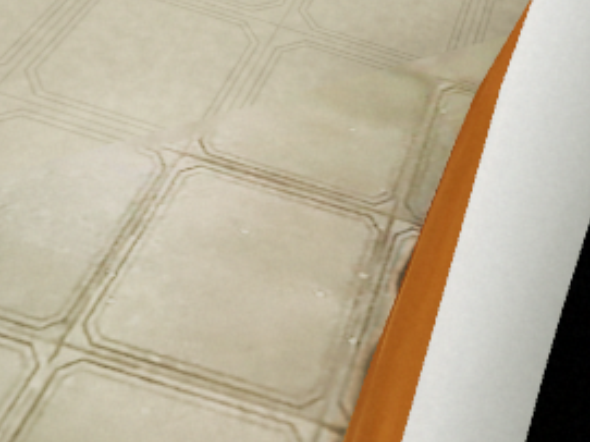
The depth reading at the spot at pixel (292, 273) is 37.4 inches.
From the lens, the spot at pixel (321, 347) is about 35.1 inches away.
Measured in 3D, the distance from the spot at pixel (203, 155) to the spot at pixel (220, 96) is 4.7 inches.
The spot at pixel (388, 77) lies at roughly 46.2 inches from the camera.
